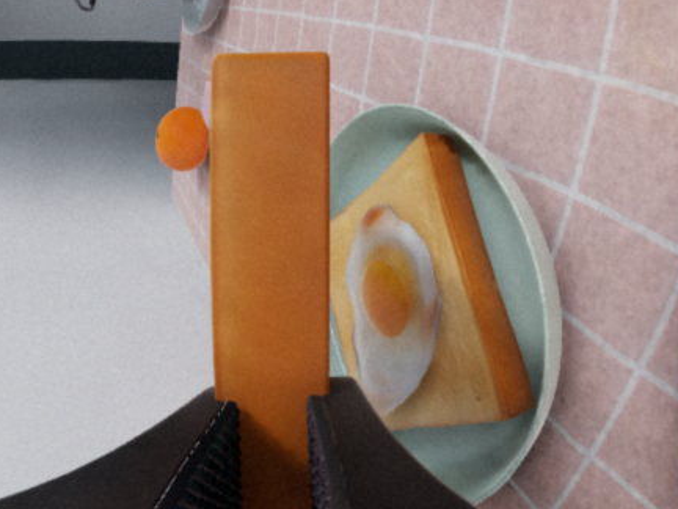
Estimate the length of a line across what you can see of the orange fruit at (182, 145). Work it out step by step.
Real span ≈ 7.2 cm
Edge pixels: (182, 106), (182, 171)
Apparent span = 171 - 106 = 65 px
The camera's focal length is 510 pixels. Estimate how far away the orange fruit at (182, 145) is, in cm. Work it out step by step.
Depth = focal length * real span / apparent span = 510 * 7.2 / 65 = 56.5 cm
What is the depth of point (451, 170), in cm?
19.2
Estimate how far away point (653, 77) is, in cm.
12.2
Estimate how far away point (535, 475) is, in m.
0.159
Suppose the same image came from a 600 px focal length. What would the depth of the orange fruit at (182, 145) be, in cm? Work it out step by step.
Depth = focal length * real span / apparent span = 600 * 7.2 / 65 = 66.5 cm
